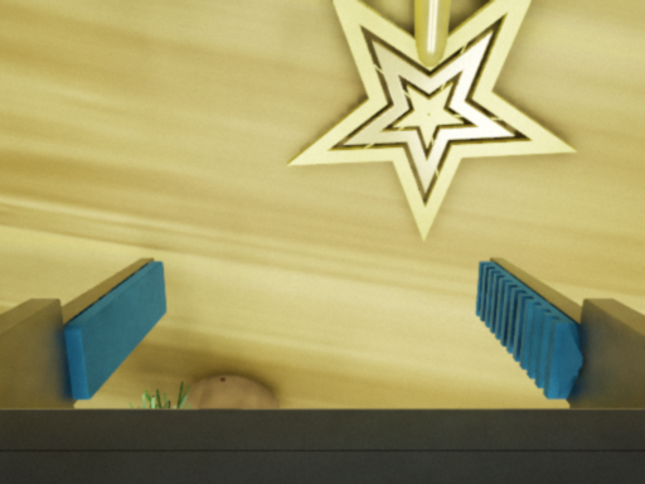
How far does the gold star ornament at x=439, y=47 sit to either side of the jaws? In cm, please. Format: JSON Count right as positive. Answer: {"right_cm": 5.1}
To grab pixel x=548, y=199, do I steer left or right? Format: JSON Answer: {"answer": "right"}
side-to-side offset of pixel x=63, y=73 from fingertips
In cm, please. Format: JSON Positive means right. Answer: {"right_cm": -12.8}
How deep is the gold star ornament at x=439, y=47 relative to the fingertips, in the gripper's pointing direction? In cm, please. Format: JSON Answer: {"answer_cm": 8.8}
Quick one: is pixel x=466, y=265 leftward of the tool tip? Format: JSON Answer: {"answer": false}
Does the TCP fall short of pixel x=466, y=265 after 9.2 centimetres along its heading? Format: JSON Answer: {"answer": true}
